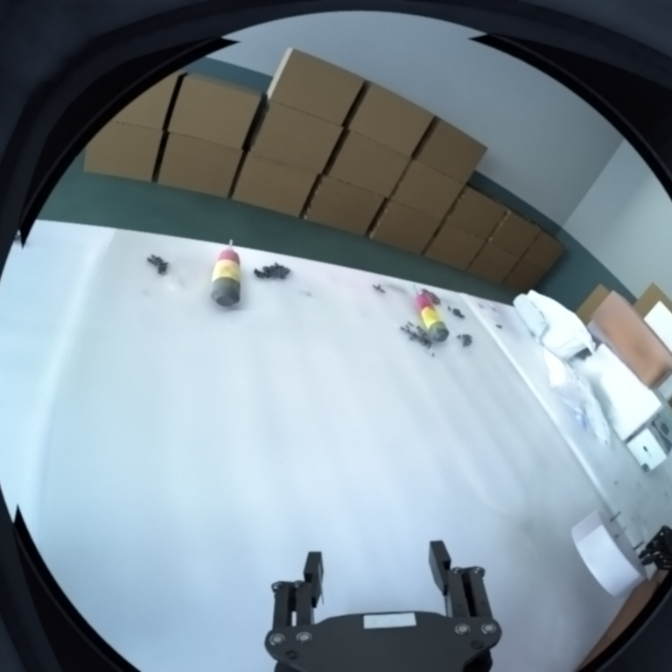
remaining gripper advance to pixel (x=210, y=431) (mm):
244
pixel (x=164, y=342) along-axis offset from fingertips (mm):
311
Hand cam up/down from the gripper's centerline for pixel (x=164, y=342):
up
pixel (x=230, y=430) fingertip range (mm):
310
sideways offset of pixel (x=210, y=431) from fingertips (mm; positive means right):
-192
